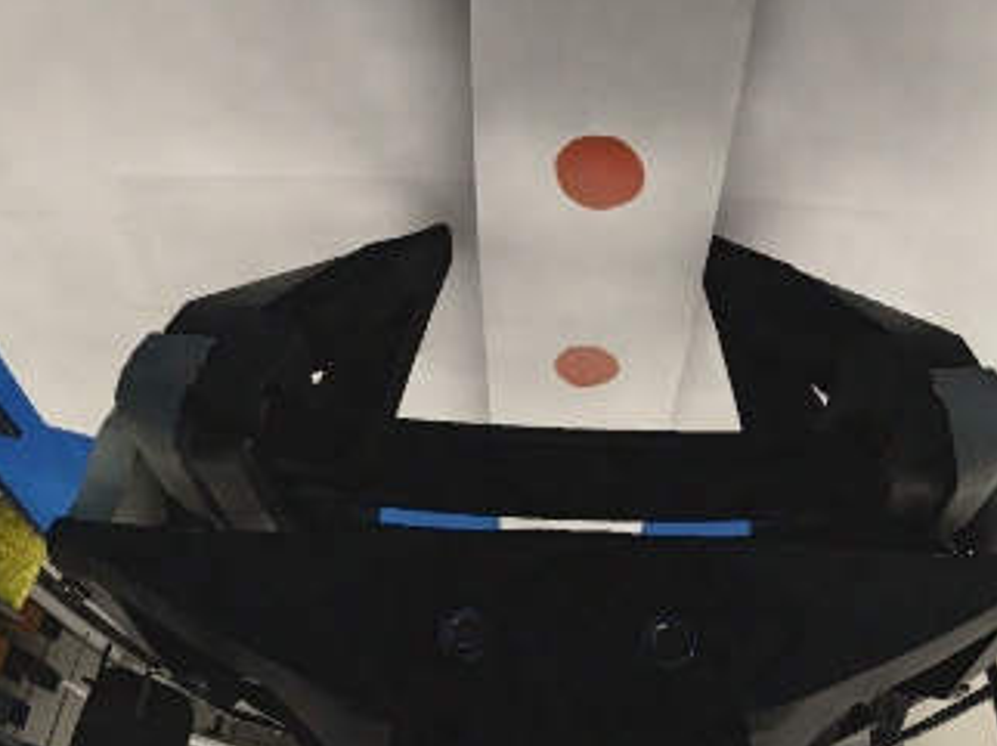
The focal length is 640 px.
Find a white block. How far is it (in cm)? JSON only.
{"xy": [596, 44], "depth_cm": 11.7}
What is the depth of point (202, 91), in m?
0.140
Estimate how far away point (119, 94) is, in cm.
13.9
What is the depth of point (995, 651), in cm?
7.5
